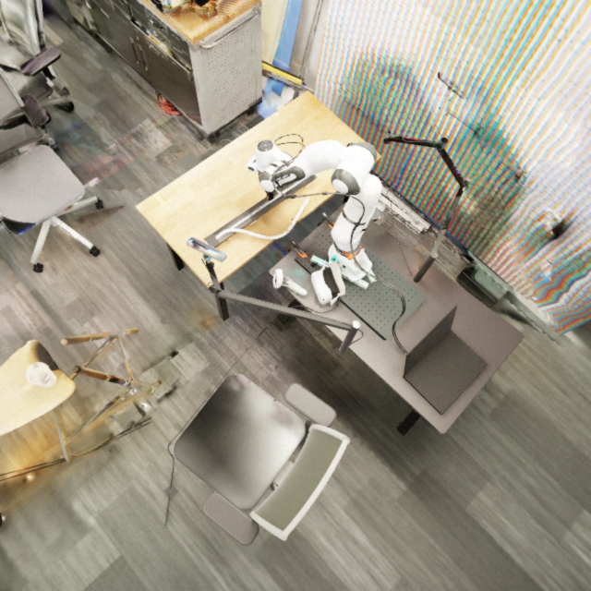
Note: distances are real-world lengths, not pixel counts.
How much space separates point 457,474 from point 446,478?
7.2cm

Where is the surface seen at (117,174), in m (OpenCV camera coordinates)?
(-1.227, -0.832, 3.485)

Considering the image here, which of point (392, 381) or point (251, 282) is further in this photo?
point (251, 282)

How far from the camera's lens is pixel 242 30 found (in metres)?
2.967

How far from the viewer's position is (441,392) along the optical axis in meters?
2.299

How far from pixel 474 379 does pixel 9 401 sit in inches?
81.45

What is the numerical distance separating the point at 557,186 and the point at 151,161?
2561 mm

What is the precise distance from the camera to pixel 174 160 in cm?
355.7

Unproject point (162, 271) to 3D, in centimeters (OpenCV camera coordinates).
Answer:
(-85.0, -15.1, 323.8)

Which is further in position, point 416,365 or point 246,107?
point 246,107

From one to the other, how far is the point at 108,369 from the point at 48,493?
0.718 meters

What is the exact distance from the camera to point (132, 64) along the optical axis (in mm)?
3604

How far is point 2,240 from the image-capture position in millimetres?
3251

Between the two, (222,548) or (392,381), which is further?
(222,548)

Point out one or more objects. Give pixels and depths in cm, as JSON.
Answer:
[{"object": "chair", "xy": [247, 443], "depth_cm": 233.2}, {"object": "stool", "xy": [14, 403], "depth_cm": 218.2}, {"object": "black slotted rail", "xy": [241, 222], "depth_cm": 252.3}, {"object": "headset", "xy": [328, 278], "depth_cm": 236.9}]

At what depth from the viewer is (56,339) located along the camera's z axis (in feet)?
9.956

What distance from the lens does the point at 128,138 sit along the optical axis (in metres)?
3.603

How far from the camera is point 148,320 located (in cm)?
311.1
